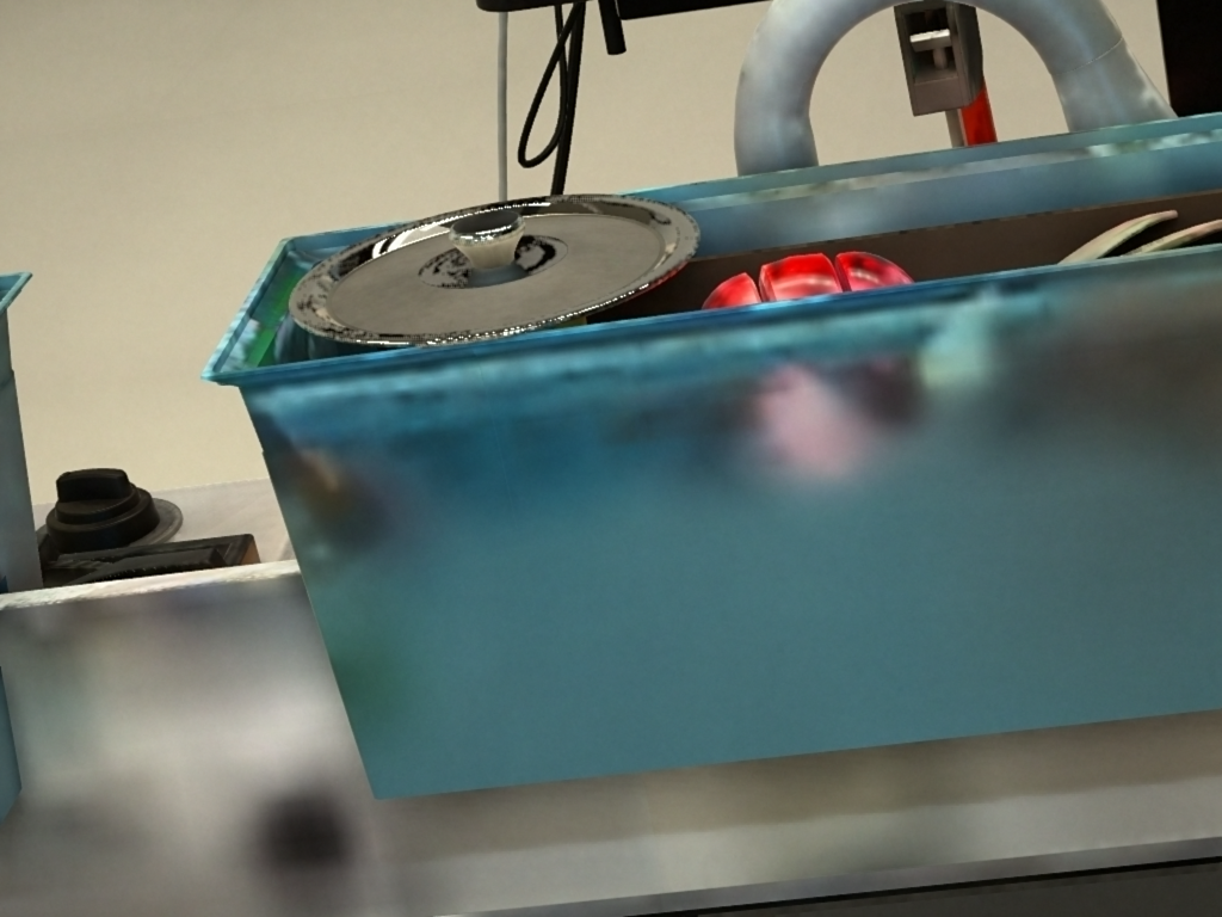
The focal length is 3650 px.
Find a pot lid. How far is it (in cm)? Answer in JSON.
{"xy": [547, 240], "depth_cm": 87.3}
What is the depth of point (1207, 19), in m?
1.386
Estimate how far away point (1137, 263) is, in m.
0.798
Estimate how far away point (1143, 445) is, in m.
0.823
